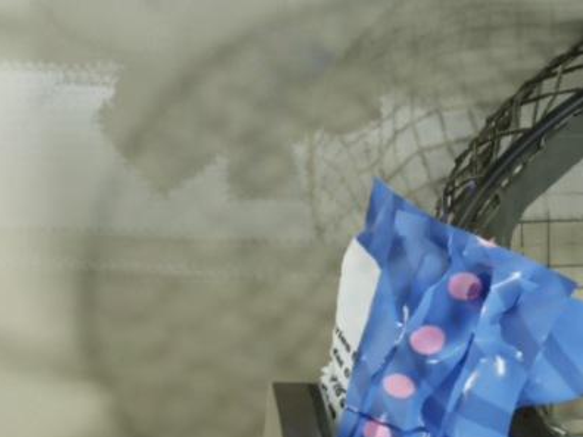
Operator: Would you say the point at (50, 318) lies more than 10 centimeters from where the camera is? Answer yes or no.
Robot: yes
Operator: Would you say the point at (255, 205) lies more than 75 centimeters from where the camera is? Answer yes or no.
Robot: no
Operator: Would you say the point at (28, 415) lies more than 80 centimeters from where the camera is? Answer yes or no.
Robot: no
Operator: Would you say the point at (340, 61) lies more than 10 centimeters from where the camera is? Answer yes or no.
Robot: yes
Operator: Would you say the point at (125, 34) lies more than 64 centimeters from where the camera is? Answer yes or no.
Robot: no
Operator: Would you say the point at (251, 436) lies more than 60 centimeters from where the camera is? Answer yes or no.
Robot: no
